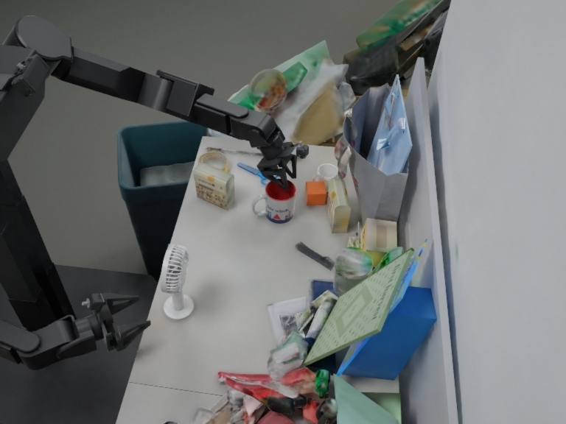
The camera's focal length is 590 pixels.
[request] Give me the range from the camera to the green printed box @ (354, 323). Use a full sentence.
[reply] The distance between the lens and the green printed box @ (354, 323) is 1.19 m.
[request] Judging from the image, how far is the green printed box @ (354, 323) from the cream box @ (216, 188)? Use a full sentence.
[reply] The distance of the green printed box @ (354, 323) from the cream box @ (216, 188) is about 0.58 m.
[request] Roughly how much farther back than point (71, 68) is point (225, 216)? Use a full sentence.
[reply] Behind point (71, 68), at a greater camera distance, sits point (225, 216), by 0.22 m.
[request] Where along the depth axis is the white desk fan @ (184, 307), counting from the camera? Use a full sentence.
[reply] In camera coordinates, the white desk fan @ (184, 307) has a depth of 1.42 m.
